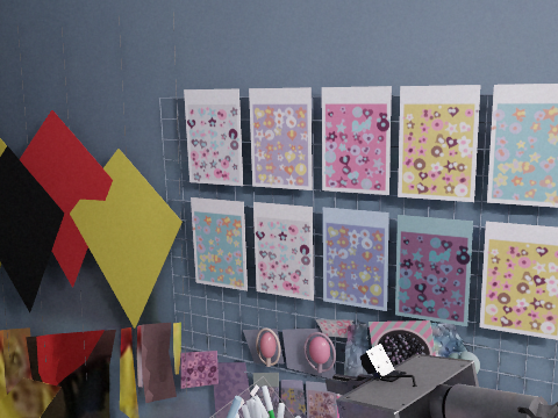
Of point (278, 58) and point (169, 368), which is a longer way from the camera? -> Point (169, 368).
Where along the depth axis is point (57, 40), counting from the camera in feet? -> Roughly 6.6ft.
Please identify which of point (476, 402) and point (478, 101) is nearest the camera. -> Point (476, 402).
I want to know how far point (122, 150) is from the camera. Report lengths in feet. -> Roughly 6.5ft.
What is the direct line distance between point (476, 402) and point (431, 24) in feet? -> Roughly 3.6ft.
